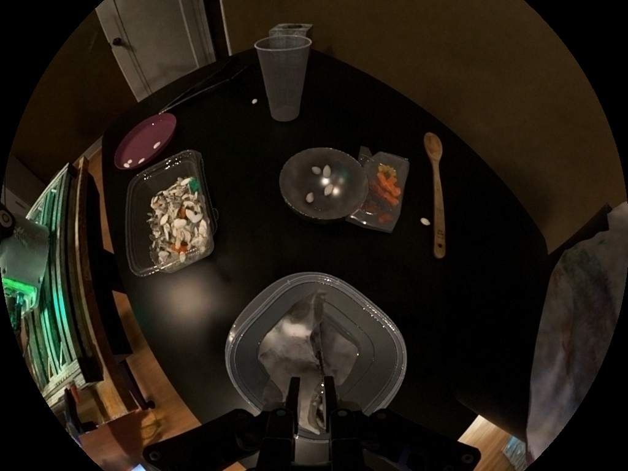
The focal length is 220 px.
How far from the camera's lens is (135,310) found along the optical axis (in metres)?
0.25

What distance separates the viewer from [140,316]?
0.820 ft

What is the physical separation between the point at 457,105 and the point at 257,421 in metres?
0.65

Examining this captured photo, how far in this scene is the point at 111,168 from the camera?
36.0 centimetres

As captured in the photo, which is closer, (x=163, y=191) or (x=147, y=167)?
(x=163, y=191)

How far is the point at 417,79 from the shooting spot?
42.7 centimetres

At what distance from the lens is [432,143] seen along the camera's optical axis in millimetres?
409

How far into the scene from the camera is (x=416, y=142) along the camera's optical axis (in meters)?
0.41

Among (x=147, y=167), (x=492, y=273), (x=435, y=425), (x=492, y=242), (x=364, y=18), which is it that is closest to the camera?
(x=435, y=425)

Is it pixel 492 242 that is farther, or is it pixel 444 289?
pixel 492 242

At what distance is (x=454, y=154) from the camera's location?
414 millimetres

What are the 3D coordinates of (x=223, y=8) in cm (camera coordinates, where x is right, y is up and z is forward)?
(-54.4, 136.6, 70.3)

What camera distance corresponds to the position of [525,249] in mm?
329

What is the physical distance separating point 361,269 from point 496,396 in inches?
9.76

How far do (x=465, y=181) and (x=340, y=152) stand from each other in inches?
11.83

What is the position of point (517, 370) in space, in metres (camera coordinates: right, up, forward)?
(0.188, -0.124, 0.109)

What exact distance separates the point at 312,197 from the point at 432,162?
26.6cm
